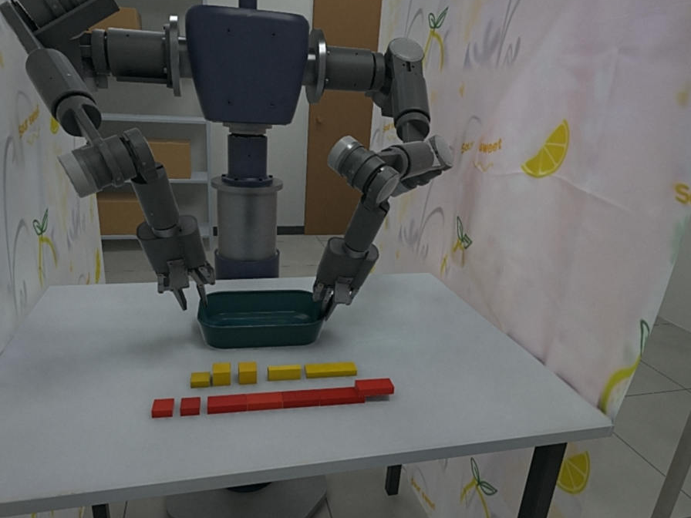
how far is it the spot at pixel 621,471 to the dark red block near 306,401
1530 millimeters.
How far is the dark teal storage tray near 274,310 from me, looking through this camera?
1040 millimeters.
How much distance separates the camera from the dark red block near 306,401?
744 millimeters.
From where this photo was taken, how far away is the long yellow block near 336,368?
836 millimeters.
Which one's nearer, the spot at pixel 162,467 or the spot at pixel 621,471?
The spot at pixel 162,467.
How far is the spot at pixel 158,287 from me, looking through this camera?
803 millimeters.
what is distance of the spot at pixel 214,42 to the camera
1046 millimeters.
